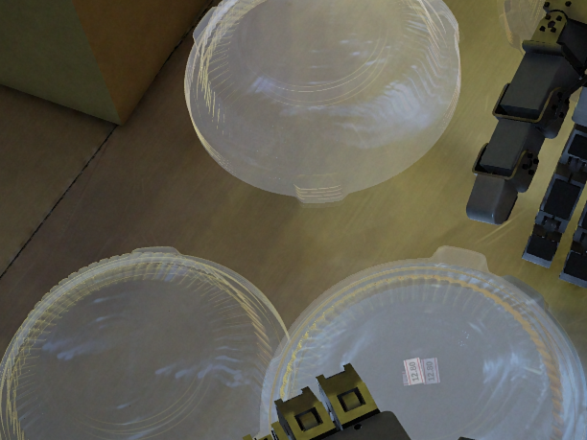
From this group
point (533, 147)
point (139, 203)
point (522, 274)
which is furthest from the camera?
point (139, 203)

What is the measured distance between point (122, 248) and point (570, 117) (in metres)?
0.40

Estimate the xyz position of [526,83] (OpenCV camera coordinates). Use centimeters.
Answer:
(15.7, -9.2, 108.9)

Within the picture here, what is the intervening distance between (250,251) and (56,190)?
193 millimetres

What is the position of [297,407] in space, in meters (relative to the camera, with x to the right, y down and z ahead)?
(0.003, 0.119, 1.024)

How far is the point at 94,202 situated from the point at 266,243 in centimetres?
16.1

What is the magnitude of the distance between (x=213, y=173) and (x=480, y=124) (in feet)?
0.77

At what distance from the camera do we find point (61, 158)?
1442 millimetres

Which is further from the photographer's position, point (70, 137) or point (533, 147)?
point (70, 137)

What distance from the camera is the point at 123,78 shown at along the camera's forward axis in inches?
55.89

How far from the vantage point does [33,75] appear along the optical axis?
1.45m

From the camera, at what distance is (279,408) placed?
1040mm

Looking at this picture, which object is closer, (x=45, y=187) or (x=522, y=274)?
(x=522, y=274)

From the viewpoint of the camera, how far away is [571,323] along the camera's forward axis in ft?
4.19

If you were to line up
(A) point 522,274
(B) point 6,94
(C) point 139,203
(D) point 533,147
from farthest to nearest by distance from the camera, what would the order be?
(B) point 6,94
(C) point 139,203
(A) point 522,274
(D) point 533,147

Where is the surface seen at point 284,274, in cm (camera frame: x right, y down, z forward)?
(-0.8, 4.5, 133.8)

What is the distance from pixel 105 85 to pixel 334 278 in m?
0.26

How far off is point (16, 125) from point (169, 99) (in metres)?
0.14

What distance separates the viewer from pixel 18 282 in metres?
1.37

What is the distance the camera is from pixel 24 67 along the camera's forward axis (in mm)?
1444

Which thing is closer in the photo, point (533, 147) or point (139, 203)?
point (533, 147)

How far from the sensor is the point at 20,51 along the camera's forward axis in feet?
4.67

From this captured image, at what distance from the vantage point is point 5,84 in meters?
1.49
